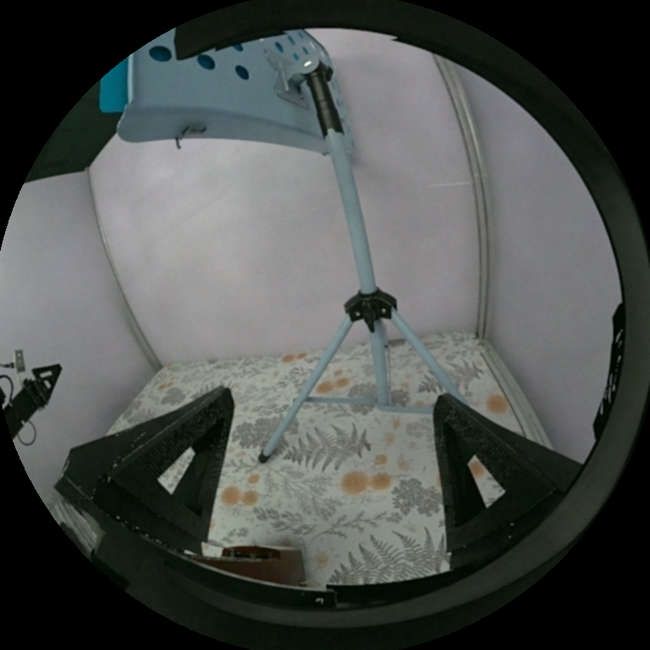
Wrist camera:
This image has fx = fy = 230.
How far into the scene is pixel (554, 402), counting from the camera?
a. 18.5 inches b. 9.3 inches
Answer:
b. 9.3 inches
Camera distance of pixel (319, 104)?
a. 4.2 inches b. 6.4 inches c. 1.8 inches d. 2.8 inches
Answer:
b. 6.4 inches
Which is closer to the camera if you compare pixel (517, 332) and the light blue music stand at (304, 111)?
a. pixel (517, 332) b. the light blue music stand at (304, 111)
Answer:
b. the light blue music stand at (304, 111)
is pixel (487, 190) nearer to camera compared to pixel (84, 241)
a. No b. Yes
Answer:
b. Yes
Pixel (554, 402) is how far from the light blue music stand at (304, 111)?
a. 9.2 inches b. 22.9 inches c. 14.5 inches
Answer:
b. 22.9 inches
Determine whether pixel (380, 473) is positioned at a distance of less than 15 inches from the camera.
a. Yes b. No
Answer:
a. Yes
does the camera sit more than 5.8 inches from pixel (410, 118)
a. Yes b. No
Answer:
a. Yes
